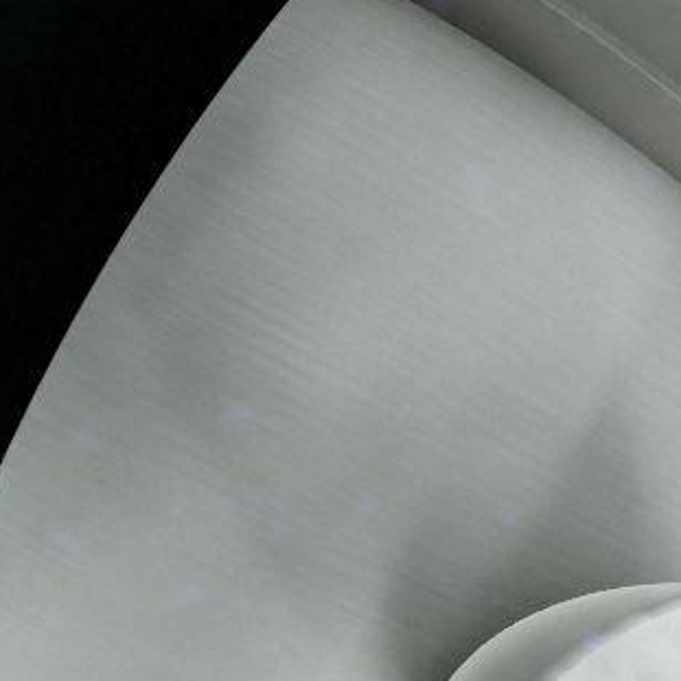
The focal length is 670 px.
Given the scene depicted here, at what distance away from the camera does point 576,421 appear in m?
0.20

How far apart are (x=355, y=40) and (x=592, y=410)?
142 millimetres

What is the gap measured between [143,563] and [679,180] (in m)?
0.22

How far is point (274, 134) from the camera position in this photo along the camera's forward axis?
0.642 ft

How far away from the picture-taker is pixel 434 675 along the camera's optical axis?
7.18 inches

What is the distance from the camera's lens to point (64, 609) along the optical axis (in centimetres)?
16.8

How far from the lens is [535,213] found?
0.678 feet

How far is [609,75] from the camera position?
191mm

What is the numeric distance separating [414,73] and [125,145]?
0.19 metres

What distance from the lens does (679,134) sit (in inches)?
7.71

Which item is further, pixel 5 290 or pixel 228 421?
pixel 5 290

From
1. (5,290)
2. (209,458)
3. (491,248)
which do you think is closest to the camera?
(209,458)

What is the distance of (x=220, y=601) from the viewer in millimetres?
176

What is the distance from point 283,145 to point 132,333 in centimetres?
7.1

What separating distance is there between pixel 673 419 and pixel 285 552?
135 millimetres

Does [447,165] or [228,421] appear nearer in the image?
[228,421]

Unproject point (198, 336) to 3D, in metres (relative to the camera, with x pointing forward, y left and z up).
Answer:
(0.185, 0.040, 0.002)

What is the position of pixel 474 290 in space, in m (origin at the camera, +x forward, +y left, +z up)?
(0.200, -0.040, 0.016)

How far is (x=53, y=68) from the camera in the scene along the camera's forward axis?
221mm

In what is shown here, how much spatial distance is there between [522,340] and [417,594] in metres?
0.08

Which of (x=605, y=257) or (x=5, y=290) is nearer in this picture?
(x=605, y=257)

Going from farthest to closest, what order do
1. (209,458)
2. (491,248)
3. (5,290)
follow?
(5,290) → (491,248) → (209,458)

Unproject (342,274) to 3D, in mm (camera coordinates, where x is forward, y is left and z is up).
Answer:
(194, -1, 19)
